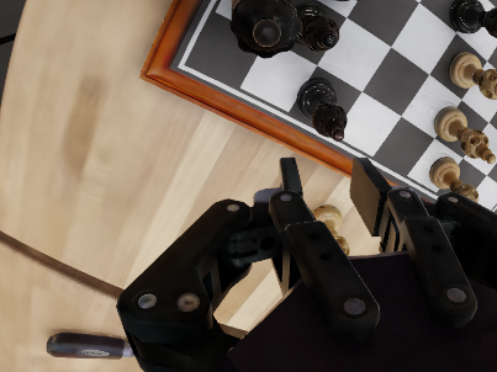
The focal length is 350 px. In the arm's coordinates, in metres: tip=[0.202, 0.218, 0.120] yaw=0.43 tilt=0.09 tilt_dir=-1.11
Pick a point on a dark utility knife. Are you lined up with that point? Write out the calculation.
Dark utility knife: at (105, 350)
Where the gripper would land: (298, 107)
Offset right in the image ~ -0.238 m
Offset up in the image ~ -0.324 m
Image right, in the arm's axes = (cos(yaw), sin(yaw)) = (cos(0.43), sin(0.43)) = (0.909, 0.417)
Image up, in the arm's axes = (-sin(yaw), cos(yaw)) = (-0.417, 0.909)
Move = offset right * image right + offset up * image up = -0.238 * (0.909, 0.417) + (-0.324) * (-0.417, 0.909) = (-0.081, -0.394) m
New position = tip + move = (0.202, 0.218) + (-0.081, -0.394) = (0.121, -0.176) m
Distance to move = sqrt((-0.081)**2 + (-0.394)**2) = 0.402 m
Lined up (within 0.02 m)? 0.402 >= 0.02, so no
